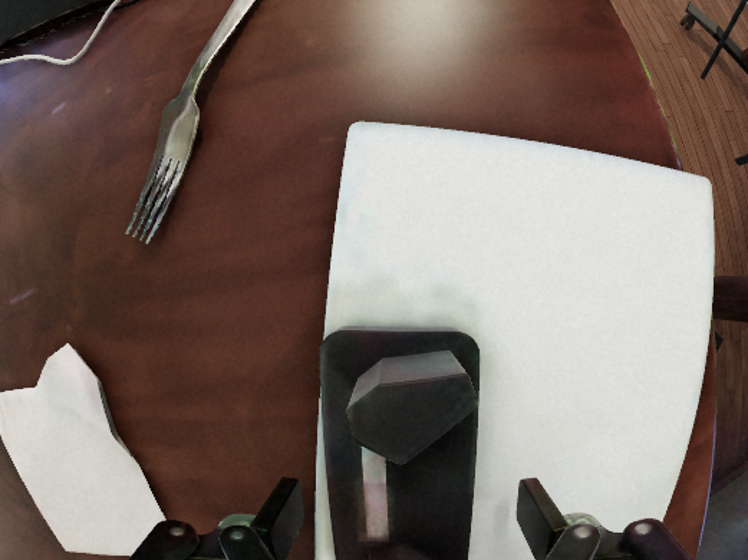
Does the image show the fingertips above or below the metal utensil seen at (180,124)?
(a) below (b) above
a
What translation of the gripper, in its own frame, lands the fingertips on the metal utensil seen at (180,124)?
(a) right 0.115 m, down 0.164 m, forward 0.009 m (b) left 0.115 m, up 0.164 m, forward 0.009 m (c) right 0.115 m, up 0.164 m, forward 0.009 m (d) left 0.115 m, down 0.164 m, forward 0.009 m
b
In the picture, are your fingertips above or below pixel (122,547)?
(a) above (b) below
a
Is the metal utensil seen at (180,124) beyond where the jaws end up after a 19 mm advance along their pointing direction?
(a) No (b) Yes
a
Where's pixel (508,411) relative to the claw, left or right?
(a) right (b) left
a
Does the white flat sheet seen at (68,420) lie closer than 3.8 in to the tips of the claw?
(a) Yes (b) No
b
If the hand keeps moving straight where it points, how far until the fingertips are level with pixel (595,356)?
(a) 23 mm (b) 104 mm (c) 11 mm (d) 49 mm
c
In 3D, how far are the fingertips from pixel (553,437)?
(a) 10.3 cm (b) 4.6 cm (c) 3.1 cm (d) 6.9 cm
d
